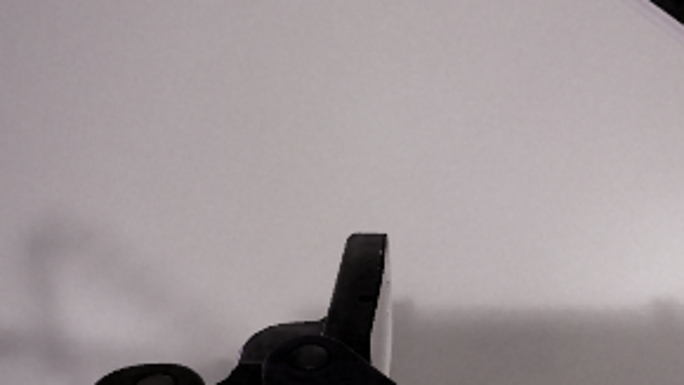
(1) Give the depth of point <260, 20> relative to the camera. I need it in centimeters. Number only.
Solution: 42.0
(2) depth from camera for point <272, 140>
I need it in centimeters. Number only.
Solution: 41.1
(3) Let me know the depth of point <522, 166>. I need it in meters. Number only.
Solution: 0.378
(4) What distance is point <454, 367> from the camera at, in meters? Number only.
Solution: 0.375
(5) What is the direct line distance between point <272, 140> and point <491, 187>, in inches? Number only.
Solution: 4.0
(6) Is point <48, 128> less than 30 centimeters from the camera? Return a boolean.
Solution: false
